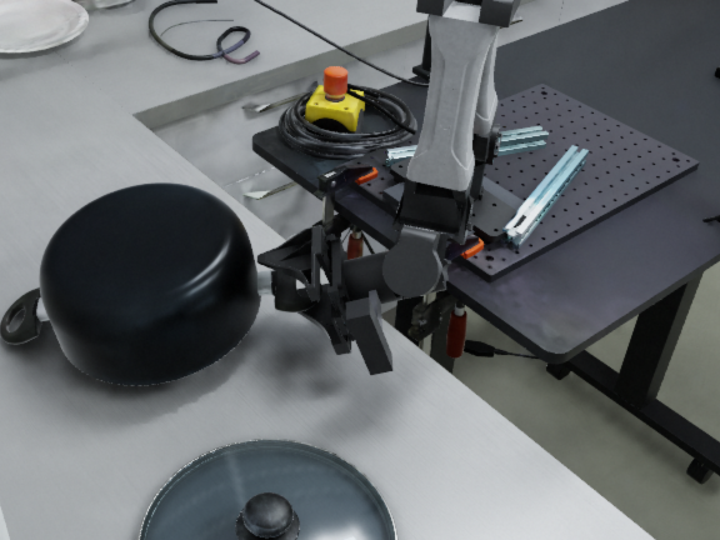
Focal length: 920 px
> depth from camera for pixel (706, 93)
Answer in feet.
5.3ft
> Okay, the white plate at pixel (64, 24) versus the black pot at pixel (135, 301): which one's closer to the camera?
The black pot
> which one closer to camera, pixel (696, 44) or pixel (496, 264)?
Pixel (496, 264)
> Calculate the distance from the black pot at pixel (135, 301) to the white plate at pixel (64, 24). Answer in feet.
3.2ft
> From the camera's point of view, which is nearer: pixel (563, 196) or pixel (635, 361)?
Pixel (563, 196)
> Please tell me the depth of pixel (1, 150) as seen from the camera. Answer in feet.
4.5ft
